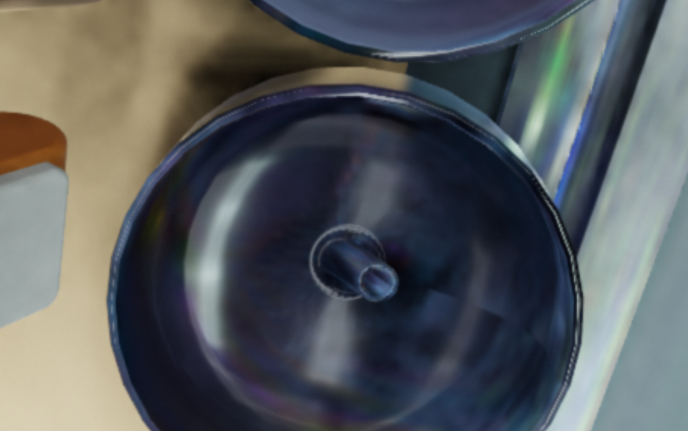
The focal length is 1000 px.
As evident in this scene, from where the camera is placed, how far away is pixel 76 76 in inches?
6.89

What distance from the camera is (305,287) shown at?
0.619 feet

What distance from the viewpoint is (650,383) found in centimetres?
21.4

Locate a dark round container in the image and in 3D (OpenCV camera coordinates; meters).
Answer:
(445, 309), at (0.019, 0.017, 0.187)

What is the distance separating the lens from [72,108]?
0.177m

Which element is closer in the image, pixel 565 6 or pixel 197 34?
pixel 565 6

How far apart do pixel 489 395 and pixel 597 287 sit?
0.109 feet

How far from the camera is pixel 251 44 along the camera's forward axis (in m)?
0.176

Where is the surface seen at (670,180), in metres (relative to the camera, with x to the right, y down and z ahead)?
(0.061, -0.007, 0.191)

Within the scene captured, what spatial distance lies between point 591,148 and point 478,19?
48mm

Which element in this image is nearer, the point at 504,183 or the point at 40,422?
the point at 504,183

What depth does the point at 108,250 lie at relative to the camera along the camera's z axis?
187mm

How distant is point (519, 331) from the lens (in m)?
0.180

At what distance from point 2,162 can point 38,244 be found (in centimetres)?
1.3

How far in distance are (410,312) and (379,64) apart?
0.152 feet

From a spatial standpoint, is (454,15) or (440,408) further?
(440,408)

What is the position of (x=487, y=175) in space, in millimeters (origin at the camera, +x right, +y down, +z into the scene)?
(25, -7, 174)

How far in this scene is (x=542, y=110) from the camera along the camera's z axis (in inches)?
7.27
